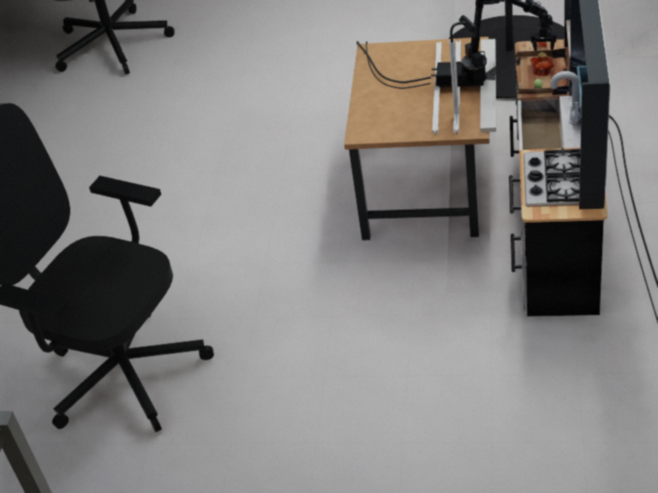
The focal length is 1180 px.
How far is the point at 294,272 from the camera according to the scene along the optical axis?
477.6 cm

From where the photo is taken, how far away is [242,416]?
167.64 inches

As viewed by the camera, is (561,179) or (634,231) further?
(634,231)

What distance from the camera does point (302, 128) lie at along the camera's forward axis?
5.481 meters

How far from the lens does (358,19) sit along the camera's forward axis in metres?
6.114

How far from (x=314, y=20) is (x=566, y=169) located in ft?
7.702

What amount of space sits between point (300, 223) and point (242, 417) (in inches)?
41.07

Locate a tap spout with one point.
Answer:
(554, 82)

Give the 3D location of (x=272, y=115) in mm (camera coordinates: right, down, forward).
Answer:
(-270, -624, 5590)

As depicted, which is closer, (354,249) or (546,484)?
(546,484)

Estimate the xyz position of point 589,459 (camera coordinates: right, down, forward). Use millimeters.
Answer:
(868, 711, 3934)

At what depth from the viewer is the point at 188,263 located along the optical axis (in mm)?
4898

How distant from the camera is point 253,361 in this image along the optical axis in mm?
4447

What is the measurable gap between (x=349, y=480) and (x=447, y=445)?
0.358 m

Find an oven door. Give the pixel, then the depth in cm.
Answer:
[523,264], 427.3 cm

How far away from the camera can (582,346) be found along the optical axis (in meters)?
4.299

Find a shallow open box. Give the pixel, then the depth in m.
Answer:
(547, 52), 4.740 m

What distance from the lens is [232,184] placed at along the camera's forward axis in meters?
5.244

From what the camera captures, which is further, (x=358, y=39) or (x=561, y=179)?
(x=358, y=39)

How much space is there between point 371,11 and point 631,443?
3004mm
